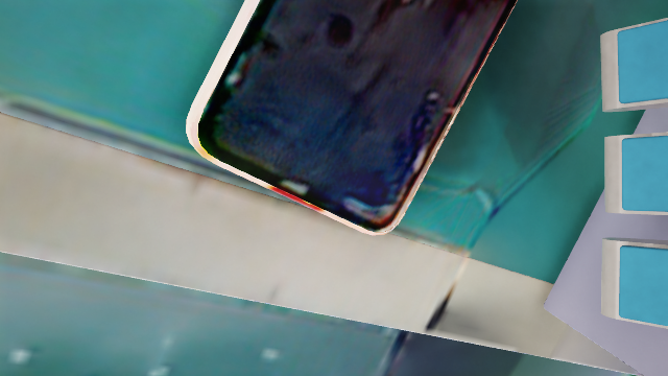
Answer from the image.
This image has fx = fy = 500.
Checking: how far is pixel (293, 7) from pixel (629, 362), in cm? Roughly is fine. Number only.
18

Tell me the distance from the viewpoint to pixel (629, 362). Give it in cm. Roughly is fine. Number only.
20

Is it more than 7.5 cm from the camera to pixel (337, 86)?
yes

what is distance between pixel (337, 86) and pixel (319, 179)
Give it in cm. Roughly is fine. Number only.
3

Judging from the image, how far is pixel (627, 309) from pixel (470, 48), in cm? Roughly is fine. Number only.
9

